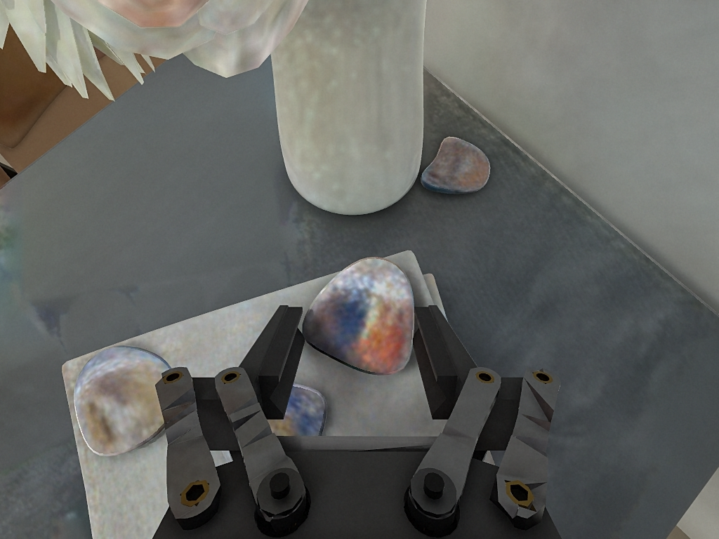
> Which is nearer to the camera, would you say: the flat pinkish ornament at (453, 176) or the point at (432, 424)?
point at (432, 424)
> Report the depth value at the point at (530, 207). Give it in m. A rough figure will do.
0.29
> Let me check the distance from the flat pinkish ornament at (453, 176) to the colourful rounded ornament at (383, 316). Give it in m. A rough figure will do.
0.18
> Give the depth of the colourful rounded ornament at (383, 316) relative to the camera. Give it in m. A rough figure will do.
0.17
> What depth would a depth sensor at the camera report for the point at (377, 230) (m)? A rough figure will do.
0.29
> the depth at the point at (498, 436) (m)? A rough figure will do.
0.11
